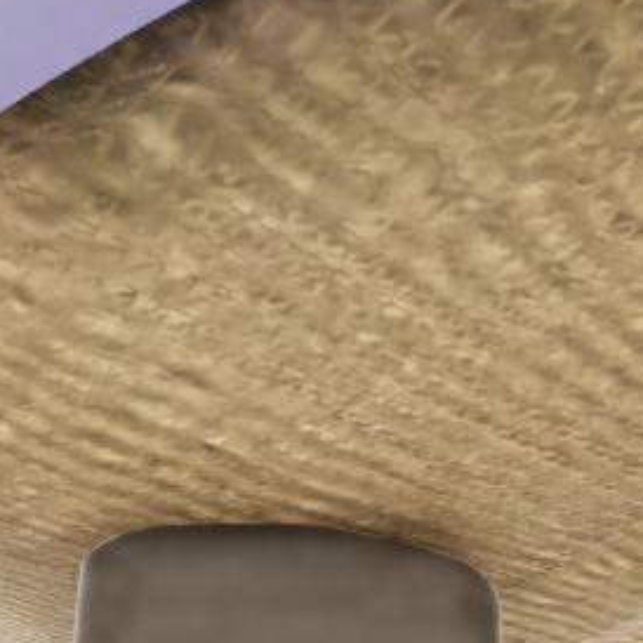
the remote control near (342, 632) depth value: 3 in
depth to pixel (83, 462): 3 in
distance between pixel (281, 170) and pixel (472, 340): 1 in
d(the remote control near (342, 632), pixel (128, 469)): 1 in
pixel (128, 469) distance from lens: 3 in
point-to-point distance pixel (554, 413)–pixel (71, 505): 2 in
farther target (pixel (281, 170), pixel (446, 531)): pixel (446, 531)
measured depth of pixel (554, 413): 3 in
